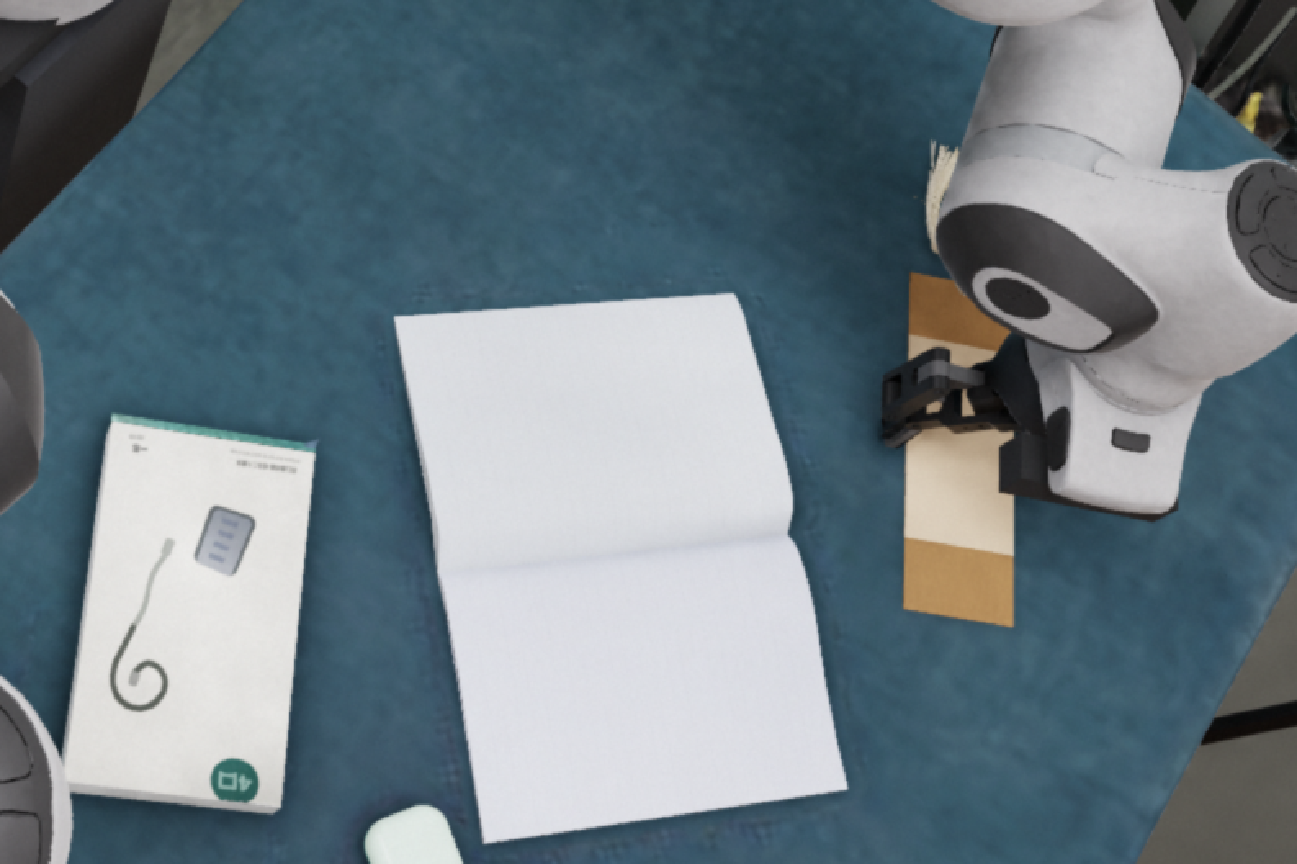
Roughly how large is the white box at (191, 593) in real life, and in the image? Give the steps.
Physical size ≈ 19.4 cm
Edges: (168, 803), (210, 428)
Apparent size = √((210 - 168)² + (803 - 428)²) = 377 px
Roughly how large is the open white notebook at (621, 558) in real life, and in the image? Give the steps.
Physical size ≈ 28.8 cm
Edges: (578, 304), (665, 816)
Apparent size = √((665 - 578)² + (816 - 304)²) = 519 px
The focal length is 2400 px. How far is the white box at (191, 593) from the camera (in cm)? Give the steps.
Distance = focal length × physical size / apparent size = 2400 × 19.4 / 377 = 123.5 cm
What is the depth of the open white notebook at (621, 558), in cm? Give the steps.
Distance = focal length × physical size / apparent size = 2400 × 28.8 / 519 = 133.2 cm
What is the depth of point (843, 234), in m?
1.438
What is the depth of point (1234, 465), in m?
1.456
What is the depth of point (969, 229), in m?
1.135
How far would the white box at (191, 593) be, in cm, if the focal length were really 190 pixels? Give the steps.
Distance = focal length × physical size / apparent size = 190 × 19.4 / 377 = 9.8 cm
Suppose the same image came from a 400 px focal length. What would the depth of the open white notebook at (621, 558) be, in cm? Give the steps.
Distance = focal length × physical size / apparent size = 400 × 28.8 / 519 = 22.2 cm
